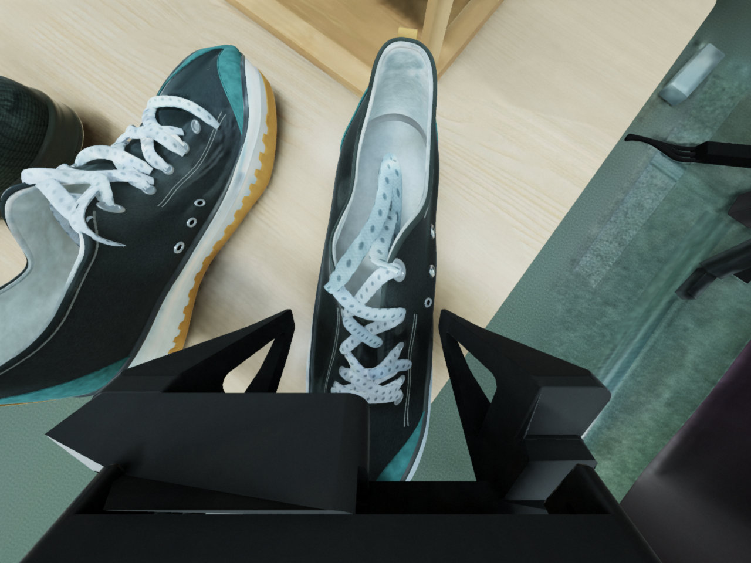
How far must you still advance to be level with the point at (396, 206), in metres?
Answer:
About 0.023 m.
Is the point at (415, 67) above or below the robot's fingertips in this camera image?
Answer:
In the camera image, the point at (415, 67) is above the robot's fingertips.
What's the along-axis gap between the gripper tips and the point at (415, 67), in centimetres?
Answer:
Something like 3.6 cm.
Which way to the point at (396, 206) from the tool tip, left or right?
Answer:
Right, that's it.
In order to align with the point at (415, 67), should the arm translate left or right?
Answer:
From what I can see, right.
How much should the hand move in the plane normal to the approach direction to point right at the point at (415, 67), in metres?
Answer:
Shift 0.025 m right and 0.124 m up.
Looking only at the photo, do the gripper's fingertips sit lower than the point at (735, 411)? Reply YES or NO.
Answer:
NO.
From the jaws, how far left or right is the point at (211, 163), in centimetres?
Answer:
Approximately 10.1 cm left.
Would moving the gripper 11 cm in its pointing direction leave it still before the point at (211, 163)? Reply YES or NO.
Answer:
NO.
